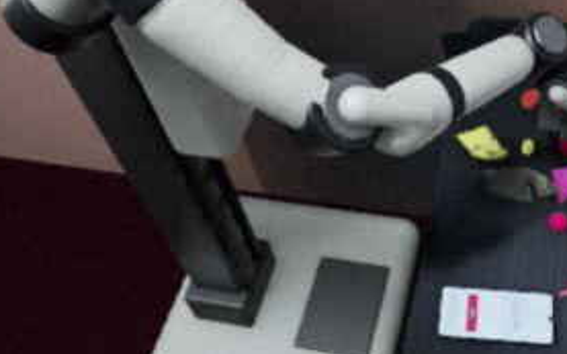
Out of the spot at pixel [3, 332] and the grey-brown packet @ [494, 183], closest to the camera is the grey-brown packet @ [494, 183].
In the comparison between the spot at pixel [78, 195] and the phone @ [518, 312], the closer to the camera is the phone @ [518, 312].
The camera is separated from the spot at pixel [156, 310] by 1.86 meters.
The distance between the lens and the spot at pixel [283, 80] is 0.68 meters.
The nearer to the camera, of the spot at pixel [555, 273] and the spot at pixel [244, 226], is the spot at pixel [555, 273].
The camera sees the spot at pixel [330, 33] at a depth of 1.43 meters.
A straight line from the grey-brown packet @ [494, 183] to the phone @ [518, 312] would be 0.19 meters long.
